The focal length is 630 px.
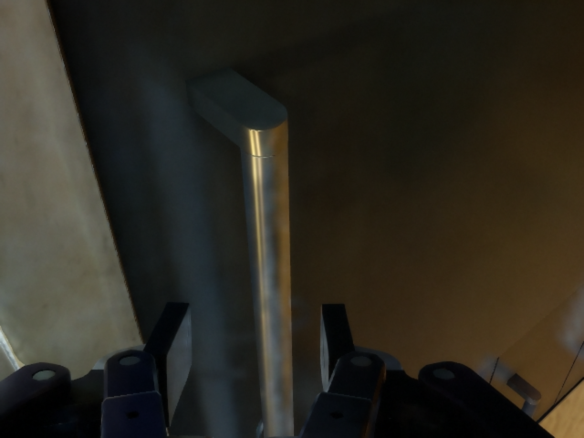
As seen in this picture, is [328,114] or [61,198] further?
[328,114]

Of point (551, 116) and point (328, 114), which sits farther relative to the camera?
point (551, 116)

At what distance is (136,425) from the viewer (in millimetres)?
117

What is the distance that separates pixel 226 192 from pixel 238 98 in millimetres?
49

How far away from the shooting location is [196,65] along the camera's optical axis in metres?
0.177

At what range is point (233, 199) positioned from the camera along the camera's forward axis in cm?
21.6

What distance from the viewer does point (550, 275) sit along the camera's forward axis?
52.3 cm

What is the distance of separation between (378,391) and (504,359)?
48.4cm

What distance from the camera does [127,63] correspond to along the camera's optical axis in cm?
16.2

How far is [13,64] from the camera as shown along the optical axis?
0.132m

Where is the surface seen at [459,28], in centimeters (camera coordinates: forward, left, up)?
(25.1, -6.7, 7.6)

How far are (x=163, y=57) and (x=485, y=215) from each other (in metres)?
0.252

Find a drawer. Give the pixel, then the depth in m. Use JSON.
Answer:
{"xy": [578, 370], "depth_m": 0.857}

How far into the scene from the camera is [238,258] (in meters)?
0.235

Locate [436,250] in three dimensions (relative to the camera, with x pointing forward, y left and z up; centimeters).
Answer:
(34.8, -8.0, -1.7)

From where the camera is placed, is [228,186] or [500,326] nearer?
[228,186]

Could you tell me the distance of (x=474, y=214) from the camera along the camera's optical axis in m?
0.356

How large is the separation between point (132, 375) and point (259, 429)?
14.7 centimetres
